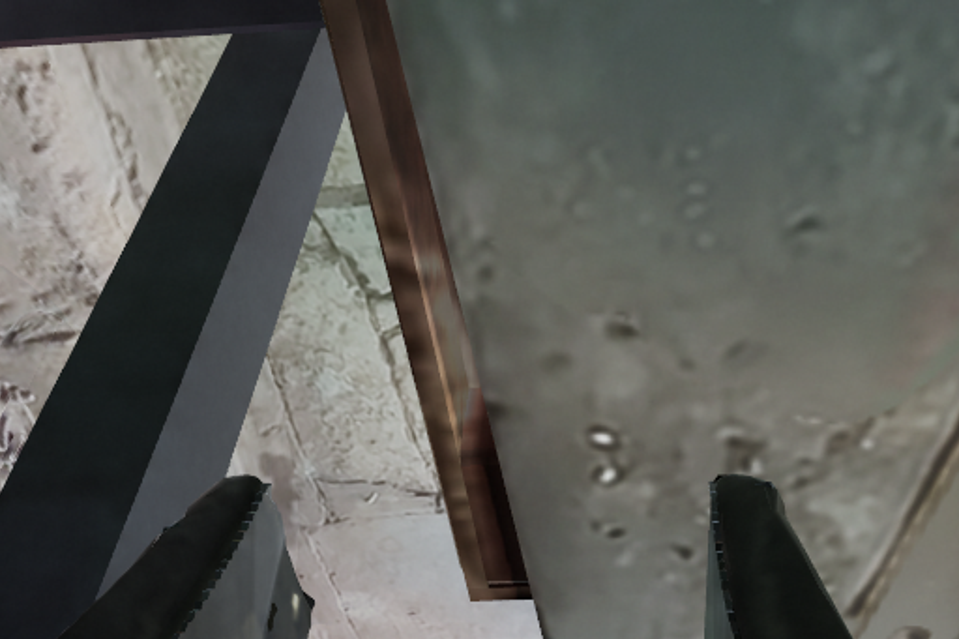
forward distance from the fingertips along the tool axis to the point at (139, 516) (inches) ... 6.4
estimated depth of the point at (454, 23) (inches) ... 5.5
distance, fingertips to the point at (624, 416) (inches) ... 3.4
